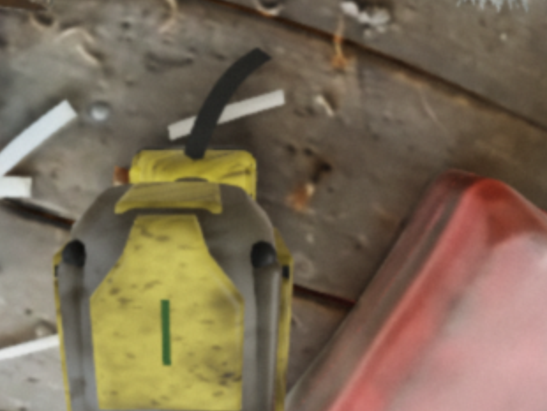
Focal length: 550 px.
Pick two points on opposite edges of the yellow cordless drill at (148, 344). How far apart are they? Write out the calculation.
Actual span ≈ 5.0 cm
Edges: (60, 353), (288, 330)
Apparent span = √((288 − 60)² + (353 − 330)²) = 229 px
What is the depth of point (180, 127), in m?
0.31
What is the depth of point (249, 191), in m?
0.28
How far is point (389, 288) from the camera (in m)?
0.30
